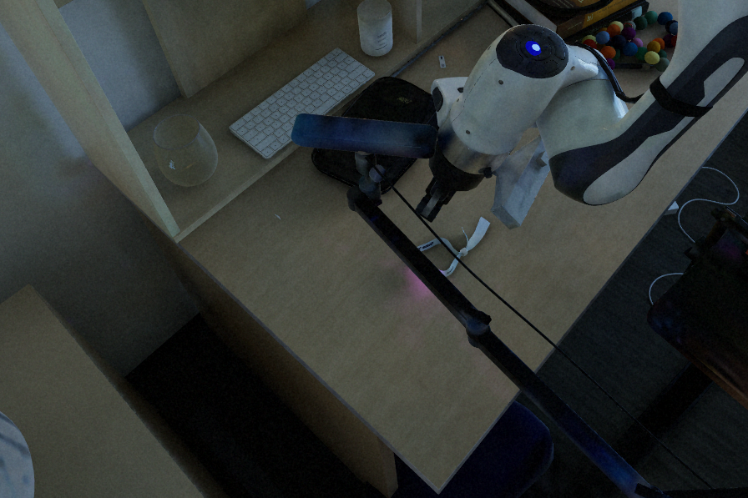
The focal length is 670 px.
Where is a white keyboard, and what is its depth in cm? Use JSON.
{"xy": [342, 69], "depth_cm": 128.0}
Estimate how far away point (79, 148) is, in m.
1.183
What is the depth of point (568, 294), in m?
1.008
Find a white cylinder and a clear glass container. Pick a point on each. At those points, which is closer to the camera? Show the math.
White cylinder: at (368, 10), depth ≈ 124.5 cm
Clear glass container: at (174, 149), depth ≈ 104.1 cm
Depths: 104.1 < 124.5
Answer: clear glass container
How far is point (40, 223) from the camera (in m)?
1.207
